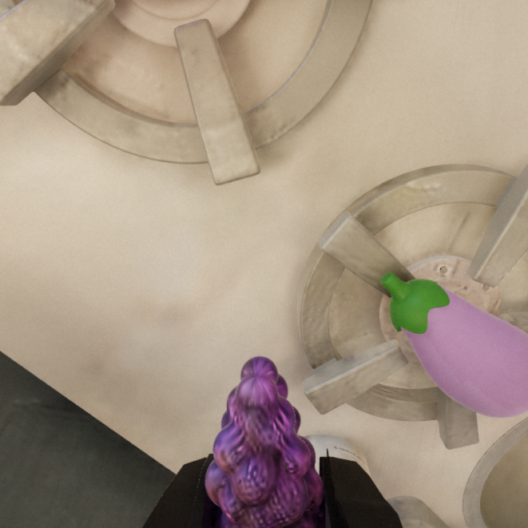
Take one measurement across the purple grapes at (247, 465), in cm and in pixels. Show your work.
Actual span: about 3.2 cm
Opposite edges: (207, 468), (315, 462)
Span in the image = sqrt((315 - 207)^2 + (468 - 462)^2) = 108 px
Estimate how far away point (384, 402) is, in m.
0.196
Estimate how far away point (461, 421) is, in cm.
18.4
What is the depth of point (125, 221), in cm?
16.2
